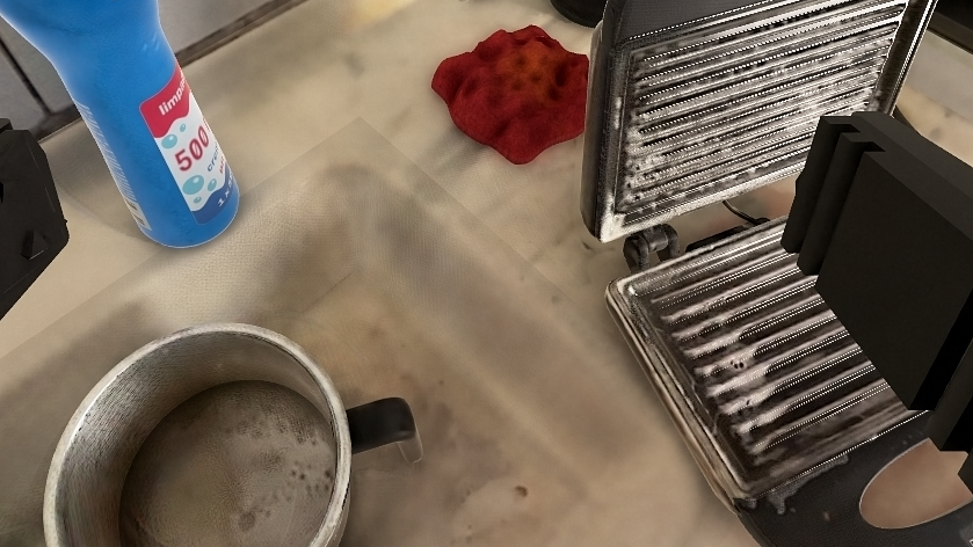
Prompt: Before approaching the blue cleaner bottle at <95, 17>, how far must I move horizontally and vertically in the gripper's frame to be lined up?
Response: Left 145 millimetres, down 40 millimetres.

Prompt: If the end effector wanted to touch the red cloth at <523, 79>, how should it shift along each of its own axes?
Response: Right 62 millimetres, down 141 millimetres, forward 404 millimetres.

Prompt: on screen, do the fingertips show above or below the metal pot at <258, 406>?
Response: Above.

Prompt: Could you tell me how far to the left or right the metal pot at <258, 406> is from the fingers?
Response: Left 121 millimetres.

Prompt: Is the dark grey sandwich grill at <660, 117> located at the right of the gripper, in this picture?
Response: Yes.

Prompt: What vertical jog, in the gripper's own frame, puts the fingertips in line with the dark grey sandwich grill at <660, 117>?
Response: Down 108 millimetres.

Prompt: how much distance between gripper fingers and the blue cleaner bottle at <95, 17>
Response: ~255 millimetres.

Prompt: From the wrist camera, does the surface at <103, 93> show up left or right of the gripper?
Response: Left.

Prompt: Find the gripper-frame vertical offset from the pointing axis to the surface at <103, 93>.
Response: Down 83 millimetres.

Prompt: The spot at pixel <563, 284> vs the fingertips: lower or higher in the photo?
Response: Lower.

